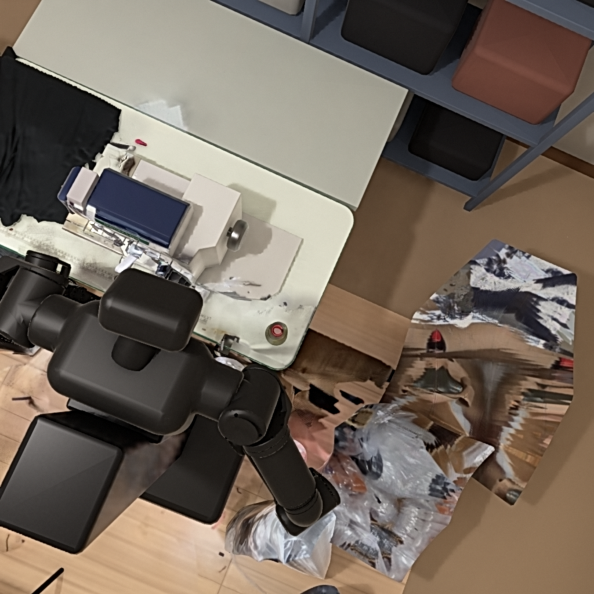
The olive green thread cone @ 271,338 appears at a camera distance of 1.49 m.
Comparing the spot at 405,77 and the industrial sewing machine @ 169,212, the more distant object is the spot at 405,77.
In camera coordinates, the handwheel @ 235,236 has a depth of 1.45 m.
Checking the spot at 275,409 against the spot at 585,78, the farther from the camera turns out to be the spot at 585,78.
